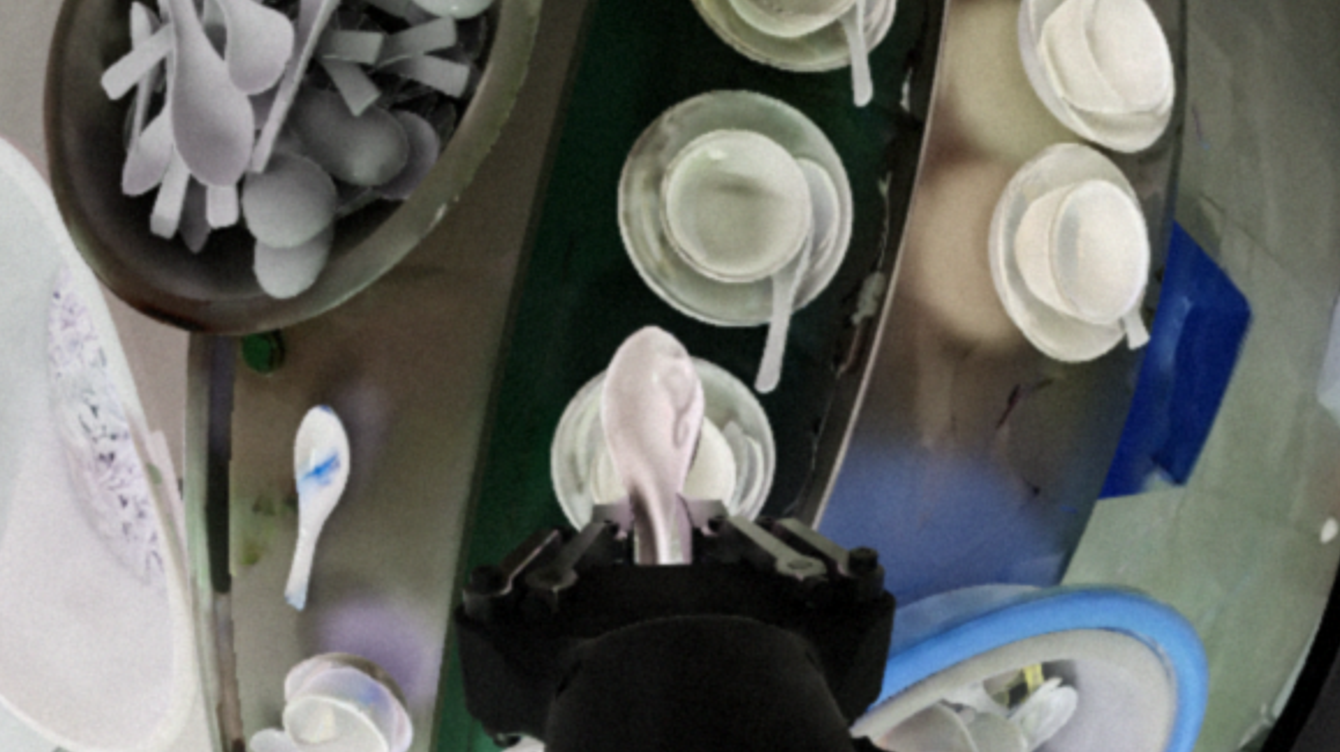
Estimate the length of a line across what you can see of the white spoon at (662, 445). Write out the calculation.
Physical span ~ 3.3 cm
Endpoints: (606, 445), (698, 445)
Apparent span = 698 - 606 = 92 px
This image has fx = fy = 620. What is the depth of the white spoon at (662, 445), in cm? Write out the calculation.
Distance from the camera = focal length * physical span / apparent span = 620 * 3.3 / 92 = 22.2 cm
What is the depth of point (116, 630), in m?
0.918
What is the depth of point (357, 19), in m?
0.233
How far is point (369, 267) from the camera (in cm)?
20.7
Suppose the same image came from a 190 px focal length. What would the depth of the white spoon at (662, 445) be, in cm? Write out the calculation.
Distance from the camera = focal length * physical span / apparent span = 190 * 3.3 / 92 = 6.8 cm
